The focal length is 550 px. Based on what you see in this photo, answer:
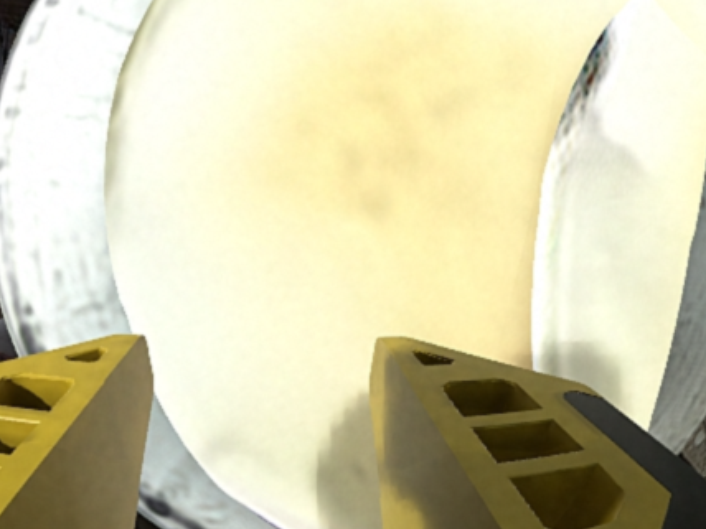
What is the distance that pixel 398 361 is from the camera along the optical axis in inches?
3.25

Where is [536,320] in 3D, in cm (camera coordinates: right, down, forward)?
(7.6, 2.4, 21.8)

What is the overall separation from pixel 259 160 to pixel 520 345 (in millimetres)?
134

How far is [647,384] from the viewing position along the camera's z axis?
0.232 meters

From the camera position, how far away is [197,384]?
0.702ft

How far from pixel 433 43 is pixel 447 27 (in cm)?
1.1

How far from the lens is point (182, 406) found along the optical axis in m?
0.213

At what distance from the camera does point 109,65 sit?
20.2 centimetres

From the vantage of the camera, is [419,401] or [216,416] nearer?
[419,401]

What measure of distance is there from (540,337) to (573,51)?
0.125 metres

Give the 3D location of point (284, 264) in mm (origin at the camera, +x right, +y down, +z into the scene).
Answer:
(-27, 0, 217)

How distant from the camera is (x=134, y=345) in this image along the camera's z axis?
3.27 inches

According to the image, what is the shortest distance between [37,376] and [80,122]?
0.169 m

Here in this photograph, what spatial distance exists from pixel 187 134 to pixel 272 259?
0.061 m

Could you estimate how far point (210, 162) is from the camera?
0.685 ft

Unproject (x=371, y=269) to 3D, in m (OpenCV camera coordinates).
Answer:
(0.008, 0.002, 0.222)

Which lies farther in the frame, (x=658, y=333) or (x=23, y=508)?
(x=658, y=333)

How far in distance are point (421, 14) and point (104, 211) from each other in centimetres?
15.7

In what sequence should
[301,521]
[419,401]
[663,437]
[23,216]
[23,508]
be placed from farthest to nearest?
1. [663,437]
2. [301,521]
3. [23,216]
4. [419,401]
5. [23,508]

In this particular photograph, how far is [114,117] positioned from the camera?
20.1 centimetres

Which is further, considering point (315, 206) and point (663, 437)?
point (663, 437)

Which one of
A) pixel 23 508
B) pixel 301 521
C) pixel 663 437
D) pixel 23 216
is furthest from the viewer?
pixel 663 437

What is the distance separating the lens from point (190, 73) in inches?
8.03
